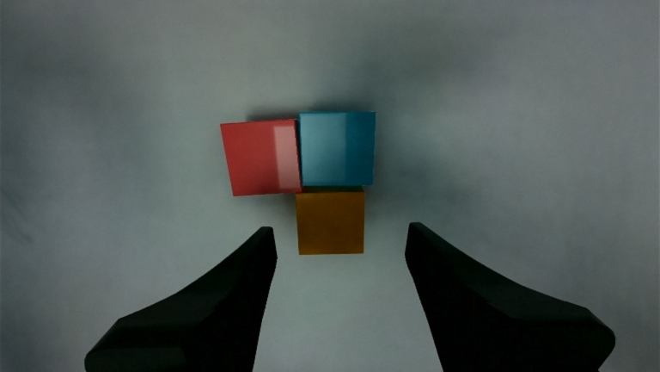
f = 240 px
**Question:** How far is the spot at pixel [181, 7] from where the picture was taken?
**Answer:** 14.5 centimetres

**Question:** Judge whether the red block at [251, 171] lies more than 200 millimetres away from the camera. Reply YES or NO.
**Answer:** NO

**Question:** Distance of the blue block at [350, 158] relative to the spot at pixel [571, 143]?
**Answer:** 16.6 centimetres

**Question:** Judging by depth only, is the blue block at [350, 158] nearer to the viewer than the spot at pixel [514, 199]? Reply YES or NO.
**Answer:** YES

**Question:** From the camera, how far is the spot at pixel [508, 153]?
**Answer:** 16.9 centimetres

